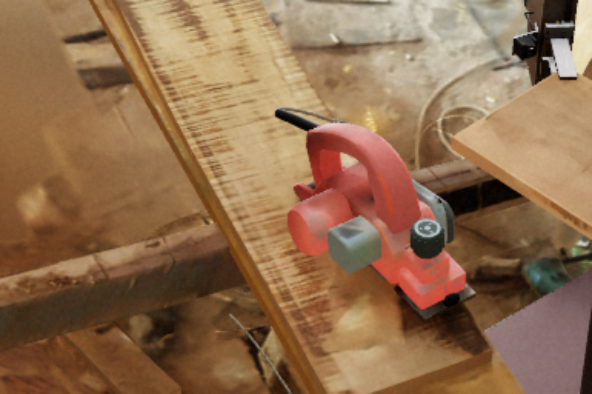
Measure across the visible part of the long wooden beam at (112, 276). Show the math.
Physical size ≈ 8.5 cm
Edges: (106, 251), (124, 318)
Apparent size = √((124 - 106)² + (318 - 251)²) = 69 px
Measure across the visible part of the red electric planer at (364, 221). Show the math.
Physical size ≈ 14.1 cm
Edges: (339, 266), (401, 158)
Apparent size = √((401 - 339)² + (266 - 158)²) = 125 px
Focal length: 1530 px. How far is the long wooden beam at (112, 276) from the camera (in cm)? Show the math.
Depth = focal length · physical size / apparent size = 1530 · 8.5 / 69 = 188.5 cm
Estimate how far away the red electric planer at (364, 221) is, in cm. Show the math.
Depth = focal length · physical size / apparent size = 1530 · 14.1 / 125 = 172.6 cm
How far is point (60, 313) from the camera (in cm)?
178.6
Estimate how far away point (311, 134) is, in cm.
181.7
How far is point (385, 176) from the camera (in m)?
1.727
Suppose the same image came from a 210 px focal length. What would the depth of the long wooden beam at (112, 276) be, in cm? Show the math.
Depth = focal length · physical size / apparent size = 210 · 8.5 / 69 = 25.9 cm
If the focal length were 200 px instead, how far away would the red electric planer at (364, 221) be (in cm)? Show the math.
Depth = focal length · physical size / apparent size = 200 · 14.1 / 125 = 22.6 cm
